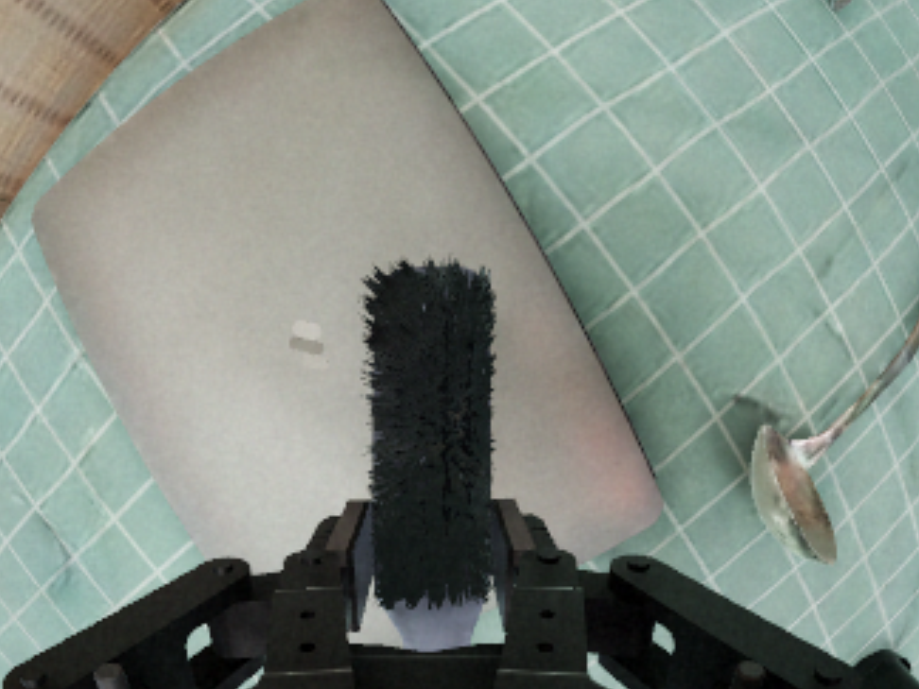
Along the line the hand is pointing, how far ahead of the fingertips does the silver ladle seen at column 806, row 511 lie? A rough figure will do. 8 cm
